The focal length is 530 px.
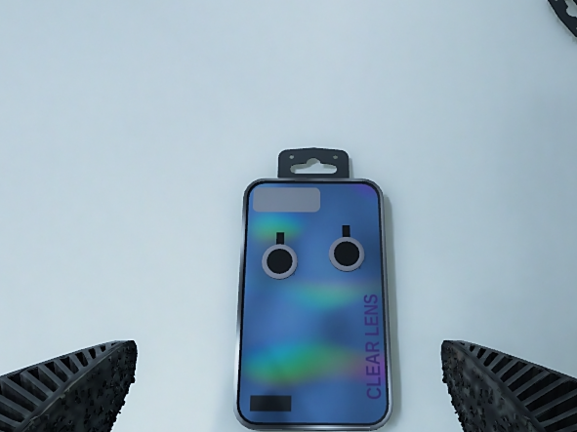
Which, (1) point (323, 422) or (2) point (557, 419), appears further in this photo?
(1) point (323, 422)

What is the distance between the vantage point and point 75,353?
12.4cm

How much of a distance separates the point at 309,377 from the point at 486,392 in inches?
3.41

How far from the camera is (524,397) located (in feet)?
0.342

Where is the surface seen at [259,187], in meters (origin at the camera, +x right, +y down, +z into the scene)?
(-0.011, -0.011, 0.211)

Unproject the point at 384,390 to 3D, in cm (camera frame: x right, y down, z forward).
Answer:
(3.3, 6.0, 18.5)

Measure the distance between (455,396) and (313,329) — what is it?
73 millimetres

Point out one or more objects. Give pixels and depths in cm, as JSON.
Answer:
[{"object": "blue shiny packet", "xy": [294, 352], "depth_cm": 19.0}]

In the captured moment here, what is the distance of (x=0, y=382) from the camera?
0.368ft

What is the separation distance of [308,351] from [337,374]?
0.013 meters

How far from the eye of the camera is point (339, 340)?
0.191 m

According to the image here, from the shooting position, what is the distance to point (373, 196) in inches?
8.17

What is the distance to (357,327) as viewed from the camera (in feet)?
0.629

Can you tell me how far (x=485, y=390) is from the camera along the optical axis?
110 mm

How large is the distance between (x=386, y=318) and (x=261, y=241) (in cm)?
5.4

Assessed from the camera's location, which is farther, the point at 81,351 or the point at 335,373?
the point at 335,373

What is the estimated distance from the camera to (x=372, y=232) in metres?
0.203

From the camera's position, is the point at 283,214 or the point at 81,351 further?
the point at 283,214
